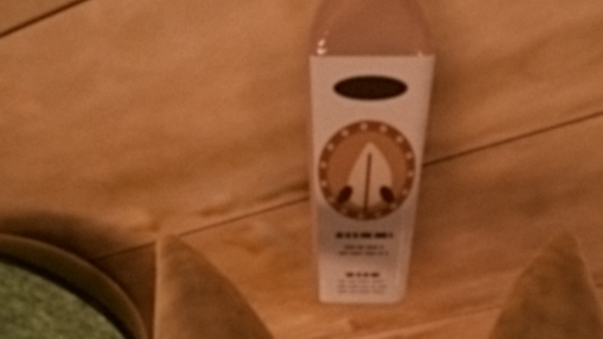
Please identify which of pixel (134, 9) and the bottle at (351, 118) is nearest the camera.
the bottle at (351, 118)

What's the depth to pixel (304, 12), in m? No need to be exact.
0.18 m

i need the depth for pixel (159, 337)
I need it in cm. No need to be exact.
9 cm

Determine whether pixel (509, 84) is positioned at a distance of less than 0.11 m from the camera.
no

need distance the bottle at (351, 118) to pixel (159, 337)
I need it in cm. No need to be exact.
11 cm

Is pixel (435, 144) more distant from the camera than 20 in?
no

